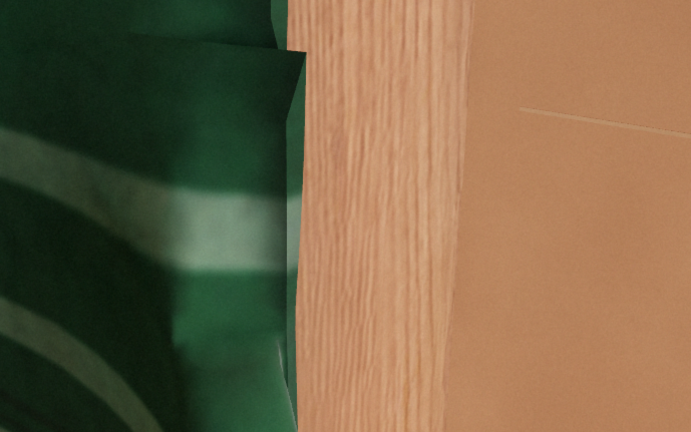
**Give me the depth of the point at (142, 41).**
Approx. 0.091m.

**Now determine: the point at (176, 213) or the point at (631, 19), which is farther from the camera?**
The point at (631, 19).

**Is distance camera to the point at (492, 311) smaller than 0.2m?**
No.

**Depth order question: does the point at (32, 271) come after the point at (589, 359) going away from the camera?**
No.

**I'd like the distance from the camera to the point at (13, 3).**
Approx. 0.101m.

**How far are the point at (32, 271) and the point at (589, 359) from each other?**
Approx. 0.249m.

